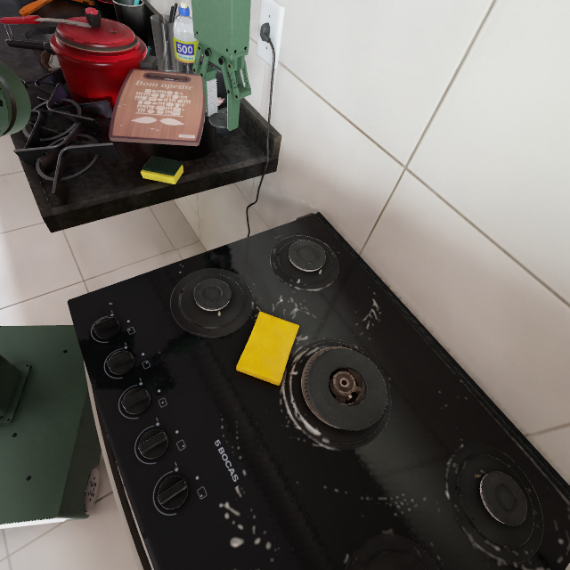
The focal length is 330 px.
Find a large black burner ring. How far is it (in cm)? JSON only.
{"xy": [326, 402], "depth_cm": 53.8}
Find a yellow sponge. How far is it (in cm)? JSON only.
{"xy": [264, 350], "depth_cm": 58.8}
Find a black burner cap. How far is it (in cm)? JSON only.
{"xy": [506, 495], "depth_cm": 50.9}
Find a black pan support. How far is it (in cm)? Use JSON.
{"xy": [61, 97], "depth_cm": 82.1}
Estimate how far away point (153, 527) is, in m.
0.44
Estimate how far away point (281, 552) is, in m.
0.45
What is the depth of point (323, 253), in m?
0.73
